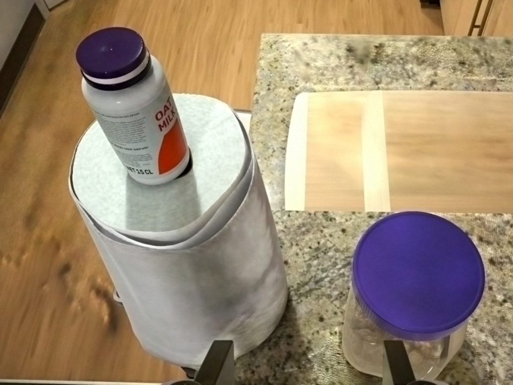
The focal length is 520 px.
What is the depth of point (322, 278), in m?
0.63
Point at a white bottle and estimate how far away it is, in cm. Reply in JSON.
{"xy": [136, 137], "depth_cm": 32.1}
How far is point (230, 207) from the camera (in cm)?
37.2
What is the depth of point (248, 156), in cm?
39.6
